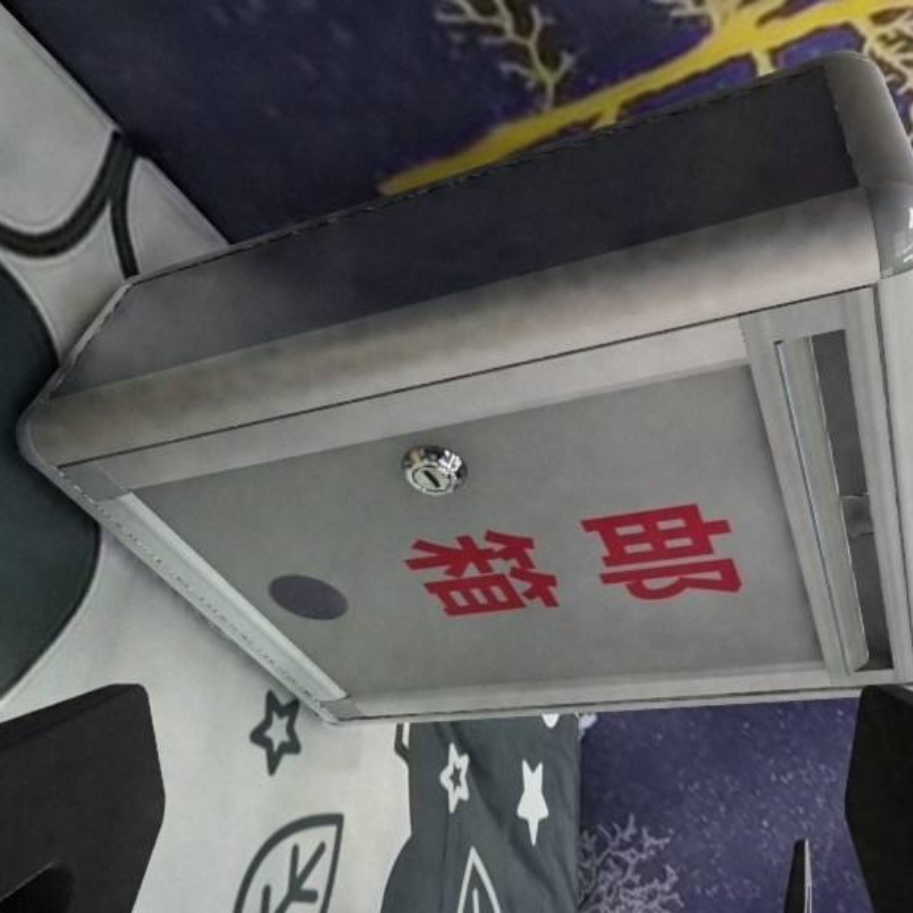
Question: What side-to-side motion aligns the claw with the silver metal mailbox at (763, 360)?
A. 2.4 inches to the left B. 2.4 inches to the right
Answer: B. 2.4 inches to the right

Question: Which is closer to the end-of-arm tool, the point at (157, 609) or the point at (880, 171)?
A. the point at (880, 171) B. the point at (157, 609)
Answer: A. the point at (880, 171)

Question: gripper pushed 2 inches where it points... still short of the silver metal mailbox?
A. No B. Yes
Answer: B. Yes

Question: Should the hand be moved left or right to match up with the point at (254, 680)?
A. left B. right
Answer: A. left

Question: what depth is the point at (254, 680) at
A. 7.2 inches B. 14.4 inches
Answer: B. 14.4 inches

